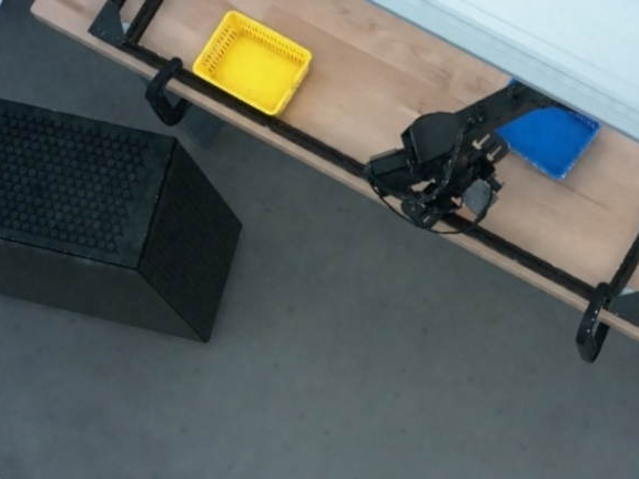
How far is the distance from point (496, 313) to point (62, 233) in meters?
0.857

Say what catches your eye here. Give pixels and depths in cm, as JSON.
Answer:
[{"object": "large black box", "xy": [104, 206], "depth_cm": 469.2}, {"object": "yellow basket", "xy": [246, 78], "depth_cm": 441.8}]

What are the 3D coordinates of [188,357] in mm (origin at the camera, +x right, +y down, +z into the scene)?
(-238, 214, 5190)

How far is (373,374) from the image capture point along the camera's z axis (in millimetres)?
5120

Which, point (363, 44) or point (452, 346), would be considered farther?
point (452, 346)

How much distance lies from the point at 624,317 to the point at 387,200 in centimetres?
40.8

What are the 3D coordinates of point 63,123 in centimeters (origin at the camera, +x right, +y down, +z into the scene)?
(-42.2, -19.1, 474.3)

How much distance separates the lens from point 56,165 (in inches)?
186.05

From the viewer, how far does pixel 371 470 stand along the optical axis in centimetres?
507.5

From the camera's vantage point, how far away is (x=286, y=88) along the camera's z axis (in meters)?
4.402

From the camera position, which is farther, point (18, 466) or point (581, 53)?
point (18, 466)

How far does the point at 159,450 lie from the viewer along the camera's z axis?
515.4 centimetres

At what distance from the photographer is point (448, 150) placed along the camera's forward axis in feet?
13.181

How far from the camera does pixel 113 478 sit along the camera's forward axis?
5155 millimetres

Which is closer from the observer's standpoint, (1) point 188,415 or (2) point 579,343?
(2) point 579,343

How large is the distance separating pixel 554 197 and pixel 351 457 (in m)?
0.969

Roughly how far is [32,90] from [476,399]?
1.037m

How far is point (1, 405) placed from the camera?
5.229 meters
